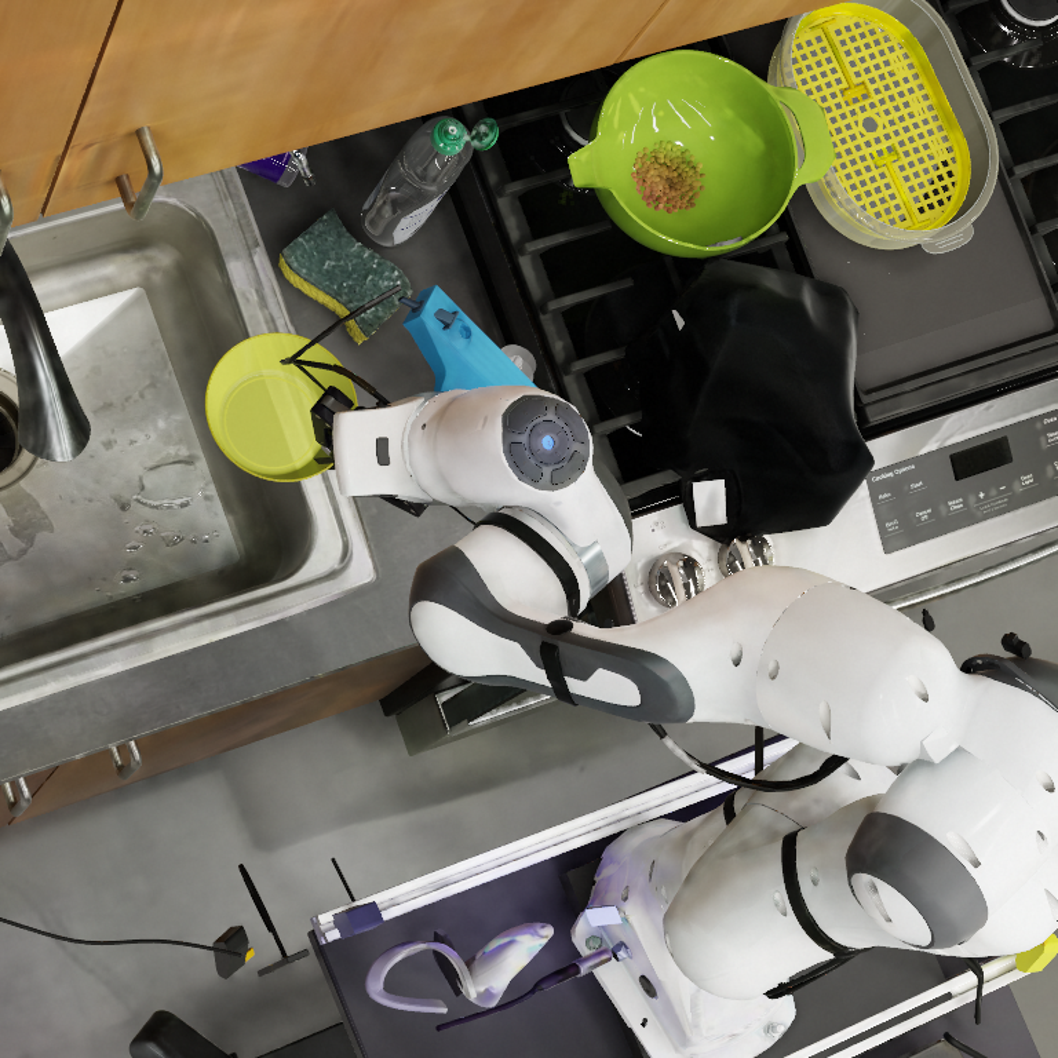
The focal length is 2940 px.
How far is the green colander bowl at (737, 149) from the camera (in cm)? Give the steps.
True size ~ 18.8 cm
Opposite edges: (622, 74), (776, 220)
Apparent size = sqrt((776 - 622)**2 + (220 - 74)**2) = 212 px
Distance = focal length * true size / apparent size = 2940 * 18.8 / 212 = 260.7 cm
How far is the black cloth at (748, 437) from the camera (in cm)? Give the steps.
True size ~ 25.1 cm
Opposite edges: (717, 257), (765, 535)
Apparent size = sqrt((765 - 717)**2 + (535 - 257)**2) = 282 px
Distance = focal length * true size / apparent size = 2940 * 25.1 / 282 = 261.7 cm
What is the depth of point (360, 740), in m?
3.477
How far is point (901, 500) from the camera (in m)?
2.707
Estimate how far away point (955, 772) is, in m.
1.915
